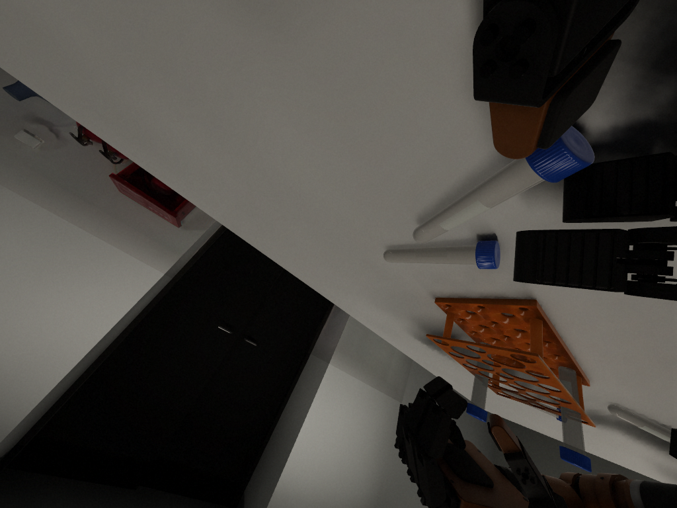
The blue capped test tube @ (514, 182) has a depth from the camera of 9.7 cm.
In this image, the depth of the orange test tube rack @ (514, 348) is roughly 27.5 cm.
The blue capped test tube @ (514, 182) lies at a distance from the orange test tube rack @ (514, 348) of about 28.5 cm.
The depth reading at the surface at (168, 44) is 14.3 cm.
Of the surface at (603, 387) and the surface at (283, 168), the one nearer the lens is the surface at (283, 168).
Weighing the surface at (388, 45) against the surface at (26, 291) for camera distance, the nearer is the surface at (388, 45).
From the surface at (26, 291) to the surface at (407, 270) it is 190.6 cm.
